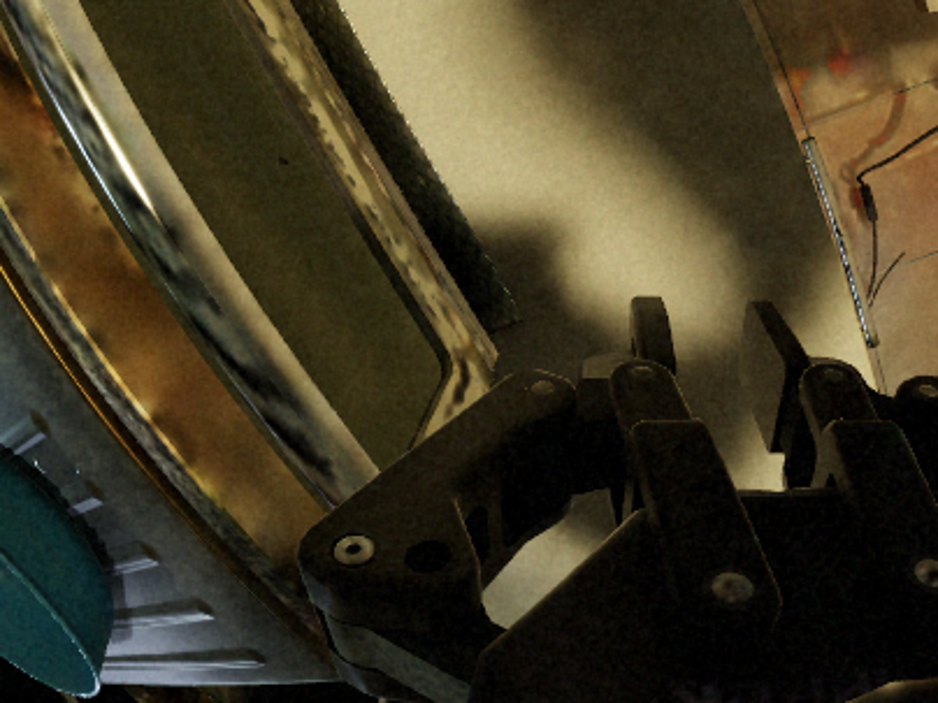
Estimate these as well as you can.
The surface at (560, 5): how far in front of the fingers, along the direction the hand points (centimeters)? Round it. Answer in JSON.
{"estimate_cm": 22}

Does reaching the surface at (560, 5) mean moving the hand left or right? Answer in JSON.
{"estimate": "left"}

